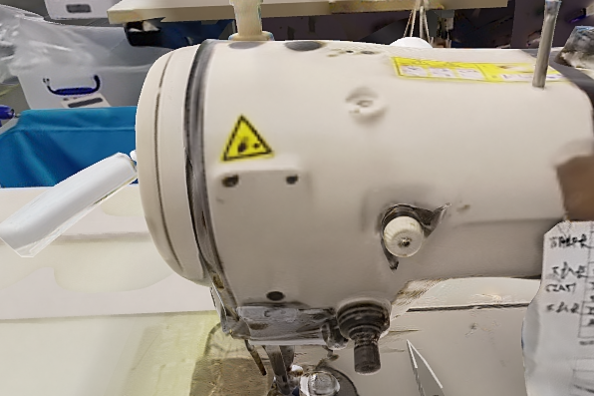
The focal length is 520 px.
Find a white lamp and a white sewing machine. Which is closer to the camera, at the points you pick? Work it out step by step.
White lamp: pixel (56, 214), depth ≈ 30.1 cm
White sewing machine: pixel (477, 158), depth ≈ 21.5 cm
Compare the depths: 21.5 < 30.1
Closer: white sewing machine
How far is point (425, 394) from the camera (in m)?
0.36
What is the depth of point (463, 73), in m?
0.24
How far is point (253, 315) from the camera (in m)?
0.26
